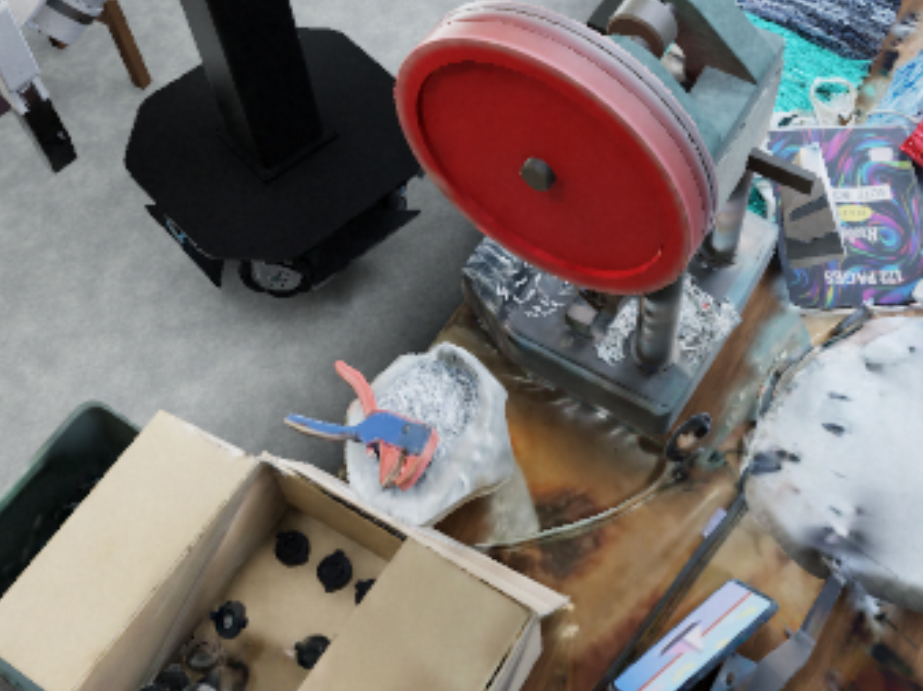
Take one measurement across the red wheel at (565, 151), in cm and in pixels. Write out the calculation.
True size ~ 27.4 cm
Endpoints: (426, 35), (691, 256)
Size in pixels = sqrt((691 - 426)**2 + (256 - 35)**2) = 345 px
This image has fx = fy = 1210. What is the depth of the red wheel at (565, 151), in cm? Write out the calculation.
Depth = focal length * true size / size in pixels = 1210 * 27.4 / 345 = 96.1 cm
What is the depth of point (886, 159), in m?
1.508
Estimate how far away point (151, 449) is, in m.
1.219
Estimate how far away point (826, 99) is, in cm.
159.8
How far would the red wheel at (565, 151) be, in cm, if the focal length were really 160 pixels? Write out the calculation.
Depth = focal length * true size / size in pixels = 160 * 27.4 / 345 = 12.7 cm
